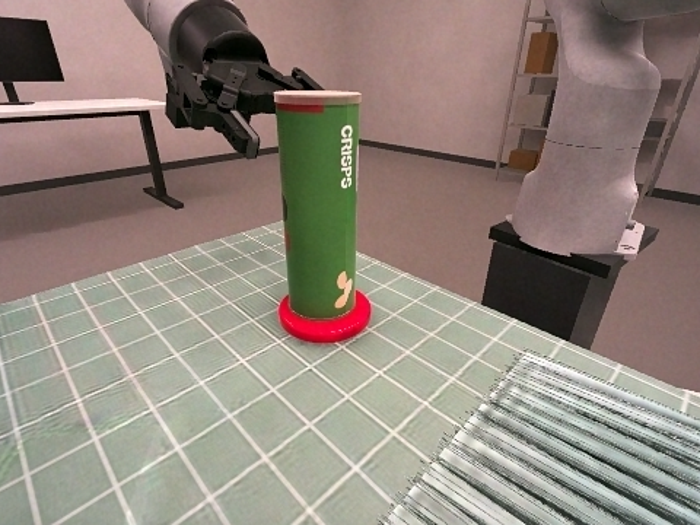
Question: Tell me the distance from the viewpoint to the green chips can at (334, 137). Write numbers in words.
Answer: Twenty-nine centimetres.

Question: If you measured straight from the green chips can at (334, 137) to the surface at (178, 273) with a ruler, what would you get? Write numbers in words.
Answer: Thirty centimetres.

Question: Given the surface at (560, 69) and the surface at (231, 347), return the one farther from the camera.
Answer: The surface at (560, 69).

Question: The surface at (184, 324) vs the surface at (305, 436): how much deeper into the scene is the first? Write numbers in words.
Answer: Twelve centimetres.

Question: Answer this for the image: the surface at (263, 289) closer to the camera than the red round disc at (320, 328)? Write 1 for yes and 0 for no.
Answer: 0

Question: From the camera, how far is the surface at (616, 79)? Write numbers in words.
Answer: Forty-three centimetres.

